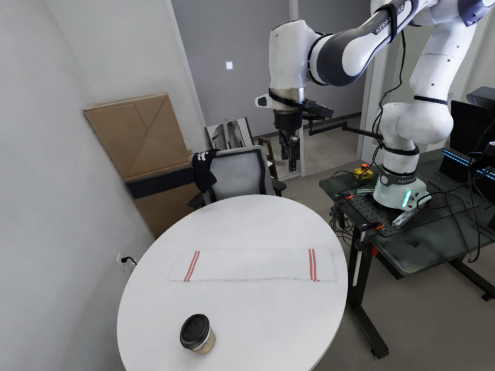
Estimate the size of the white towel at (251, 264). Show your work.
Actual size ≈ 66.7 cm
Endpoints: (174, 264), (333, 265)
Size in the image = √((333 − 174)² + (265 − 264)²) = 159 px
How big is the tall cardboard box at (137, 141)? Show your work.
Actual size ≈ 56.8 cm
Endpoints: (126, 97), (146, 172)
Size in the image = √((146 − 126)² + (172 − 97)²) = 78 px
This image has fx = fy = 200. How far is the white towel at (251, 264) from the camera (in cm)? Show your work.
Distance = focal length × actual size / size in the image = 200 × 66.7 / 159 = 83.9 cm
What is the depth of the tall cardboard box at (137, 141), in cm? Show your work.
Distance = focal length × actual size / size in the image = 200 × 56.8 / 78 = 145.6 cm
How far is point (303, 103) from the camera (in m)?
0.488
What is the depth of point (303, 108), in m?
0.503
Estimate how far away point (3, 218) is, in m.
0.679
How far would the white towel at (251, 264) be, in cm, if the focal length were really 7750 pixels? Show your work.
Distance = focal length × actual size / size in the image = 7750 × 66.7 / 159 = 3251.1 cm
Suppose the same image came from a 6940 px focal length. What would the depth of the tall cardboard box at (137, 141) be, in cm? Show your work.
Distance = focal length × actual size / size in the image = 6940 × 56.8 / 78 = 5053.7 cm
